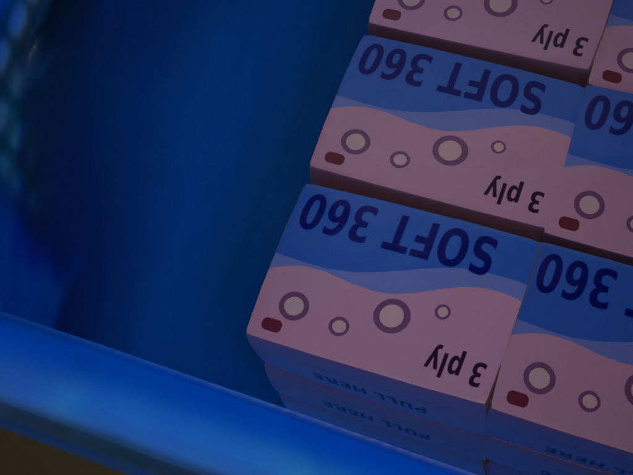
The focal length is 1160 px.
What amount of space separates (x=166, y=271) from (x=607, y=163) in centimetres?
22.8

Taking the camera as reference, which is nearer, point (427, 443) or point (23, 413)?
point (23, 413)

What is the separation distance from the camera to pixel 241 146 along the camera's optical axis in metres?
0.604

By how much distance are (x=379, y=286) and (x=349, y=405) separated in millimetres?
89

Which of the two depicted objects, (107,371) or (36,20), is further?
(36,20)

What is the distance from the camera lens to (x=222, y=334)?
63.3cm

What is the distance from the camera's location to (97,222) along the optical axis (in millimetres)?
479

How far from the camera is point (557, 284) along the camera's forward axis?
566mm

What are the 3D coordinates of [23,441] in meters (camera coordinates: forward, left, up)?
(1.178, 0.297, -0.207)

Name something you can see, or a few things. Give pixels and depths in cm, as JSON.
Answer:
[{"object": "tissue pack", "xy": [413, 295], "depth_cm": 57.2}]

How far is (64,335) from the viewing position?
0.996ft

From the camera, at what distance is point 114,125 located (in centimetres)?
47.5

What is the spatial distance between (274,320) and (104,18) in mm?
190

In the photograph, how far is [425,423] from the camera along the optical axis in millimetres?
611

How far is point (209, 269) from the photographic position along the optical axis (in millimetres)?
600

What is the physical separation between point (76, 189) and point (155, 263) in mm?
91

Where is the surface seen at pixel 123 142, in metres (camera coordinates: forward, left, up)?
(0.486, 0.080, 0.040)

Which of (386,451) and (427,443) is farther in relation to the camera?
(427,443)
